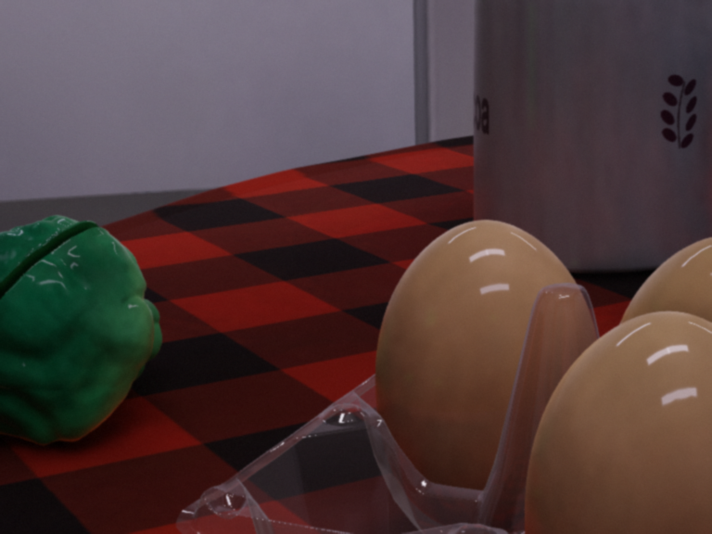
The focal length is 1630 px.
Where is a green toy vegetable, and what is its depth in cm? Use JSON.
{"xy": [46, 324], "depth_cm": 38.1}
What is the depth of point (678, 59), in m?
0.516
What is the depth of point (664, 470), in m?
0.240
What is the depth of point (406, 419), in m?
0.311
